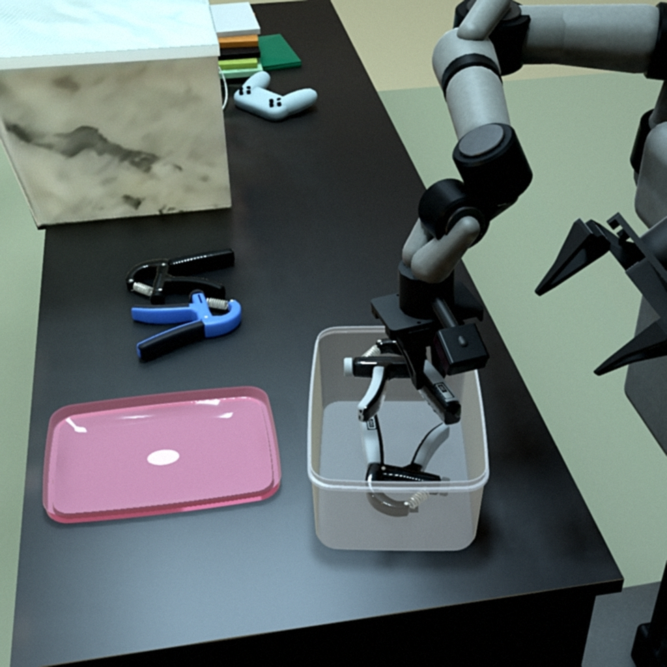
**Question:** Compute the depth of the point at (438, 296) in camera coordinates.
(a) 1.2 ft (b) 3.5 ft (c) 2.0 ft
**Answer:** b

**Question:** So how far away from us is the white game controller at (255, 88) in this picture?
(a) 6.6 ft (b) 3.4 ft
**Answer:** a

**Question:** Which has the lower depth value, the pink box lid at (171, 432) or the point at (174, 615)?
(a) the point at (174, 615) (b) the pink box lid at (171, 432)
**Answer:** a

**Question:** From where the camera sits, does the point at (91, 262) lie nearer than the point at (209, 632)?
(a) No (b) Yes
**Answer:** a

**Question:** Find the real distance, not the image one, between the white game controller at (255, 88) and the pink box lid at (171, 432).
(a) 1.5 ft (b) 3.1 ft (c) 0.7 ft (d) 6.5 ft
**Answer:** b

**Question:** Along the viewing direction, how far away is the point at (361, 246)?
(a) 5.3 ft (b) 10.0 ft (c) 19.1 ft
**Answer:** a

